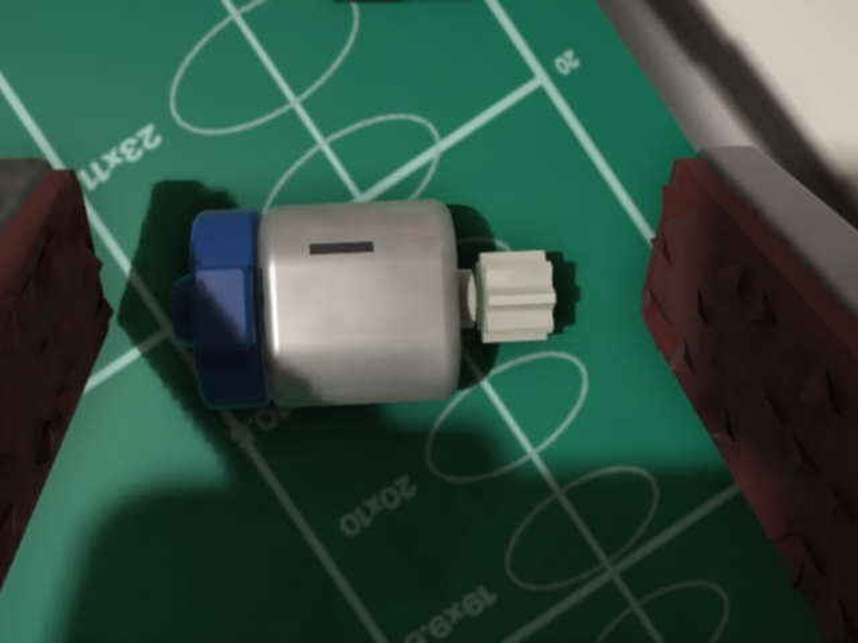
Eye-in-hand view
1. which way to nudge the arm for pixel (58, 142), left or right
left
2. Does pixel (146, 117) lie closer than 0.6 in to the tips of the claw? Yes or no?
No.
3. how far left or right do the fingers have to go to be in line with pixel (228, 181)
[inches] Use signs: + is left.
0.6
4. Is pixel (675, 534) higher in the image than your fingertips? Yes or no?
No.
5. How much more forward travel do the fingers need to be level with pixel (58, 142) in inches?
0.8
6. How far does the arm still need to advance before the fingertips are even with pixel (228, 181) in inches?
0.7
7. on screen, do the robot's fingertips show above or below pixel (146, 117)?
Below.
